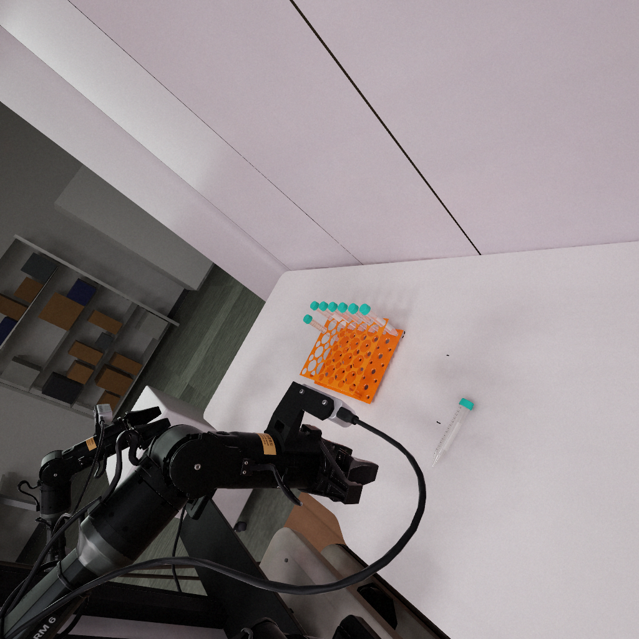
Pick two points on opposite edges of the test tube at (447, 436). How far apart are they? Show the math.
True span ≈ 10.7 cm
Edges: (432, 467), (464, 406)
Span in pixels = √((464 - 432)² + (467 - 406)²) = 69 px
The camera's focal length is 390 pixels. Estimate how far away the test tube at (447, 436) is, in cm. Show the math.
Depth = focal length · true span / span in pixels = 390 · 10.7 / 69 = 60.5 cm
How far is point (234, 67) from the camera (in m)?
0.662
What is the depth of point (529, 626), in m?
0.433
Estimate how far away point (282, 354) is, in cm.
113.5
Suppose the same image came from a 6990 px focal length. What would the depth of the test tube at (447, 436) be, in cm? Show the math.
Depth = focal length · true span / span in pixels = 6990 · 10.7 / 69 = 1084.0 cm
